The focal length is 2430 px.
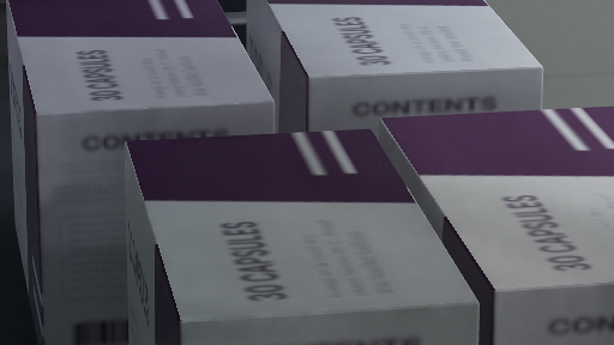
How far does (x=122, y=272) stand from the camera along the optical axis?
2.145ft

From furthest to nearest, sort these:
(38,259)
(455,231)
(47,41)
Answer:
(47,41) → (38,259) → (455,231)

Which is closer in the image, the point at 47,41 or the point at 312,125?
the point at 312,125

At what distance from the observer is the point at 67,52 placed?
0.69m

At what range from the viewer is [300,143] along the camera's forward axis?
61.3cm

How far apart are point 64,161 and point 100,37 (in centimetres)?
7.4

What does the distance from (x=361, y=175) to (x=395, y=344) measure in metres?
0.09

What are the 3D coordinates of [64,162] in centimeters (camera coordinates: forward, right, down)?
(64.1, -6.4, -0.3)

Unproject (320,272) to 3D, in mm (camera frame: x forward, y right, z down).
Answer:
(527, 3, 22)

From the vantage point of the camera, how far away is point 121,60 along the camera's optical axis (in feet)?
2.24

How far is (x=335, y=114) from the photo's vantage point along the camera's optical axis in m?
0.65

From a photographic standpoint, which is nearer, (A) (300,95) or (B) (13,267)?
(A) (300,95)

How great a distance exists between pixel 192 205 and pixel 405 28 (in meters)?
0.15

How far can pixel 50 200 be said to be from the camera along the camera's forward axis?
0.64m

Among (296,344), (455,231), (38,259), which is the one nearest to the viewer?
(296,344)

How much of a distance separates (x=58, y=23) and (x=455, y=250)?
21.4 cm

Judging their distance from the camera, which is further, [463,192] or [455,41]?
[455,41]

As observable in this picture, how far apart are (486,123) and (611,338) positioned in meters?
0.11

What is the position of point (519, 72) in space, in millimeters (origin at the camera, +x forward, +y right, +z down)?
(658, 58, -27)

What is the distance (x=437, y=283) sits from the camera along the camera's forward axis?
52.1cm

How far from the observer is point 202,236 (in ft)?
1.80

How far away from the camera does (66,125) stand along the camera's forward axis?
638mm
